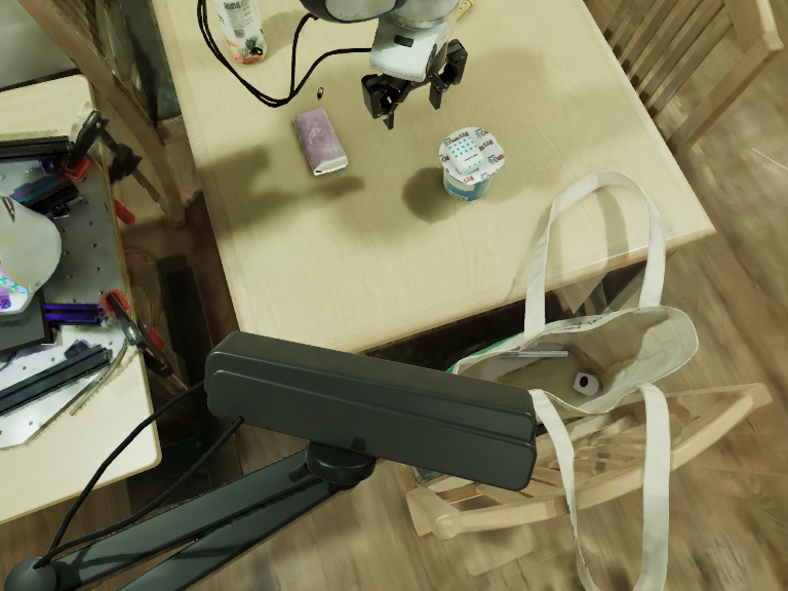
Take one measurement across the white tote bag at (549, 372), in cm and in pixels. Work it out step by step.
Actual size ≈ 27.3 cm
Opposite edges: (459, 360), (657, 388)
Apparent size = √((657 − 459)² + (388 − 360)²) = 200 px
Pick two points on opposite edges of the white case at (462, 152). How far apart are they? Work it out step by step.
Actual size ≈ 5.1 cm
Opposite edges: (455, 141), (474, 168)
Apparent size = √((474 − 455)² + (168 − 141)²) = 33 px
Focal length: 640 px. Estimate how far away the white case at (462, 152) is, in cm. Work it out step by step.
Distance = focal length × actual size / apparent size = 640 × 5.1 / 33 = 98.9 cm
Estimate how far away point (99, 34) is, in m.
1.463
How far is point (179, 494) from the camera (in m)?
1.528
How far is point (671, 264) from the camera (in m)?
1.854
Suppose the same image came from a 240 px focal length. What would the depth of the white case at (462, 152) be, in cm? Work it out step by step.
Distance = focal length × actual size / apparent size = 240 × 5.1 / 33 = 37.1 cm
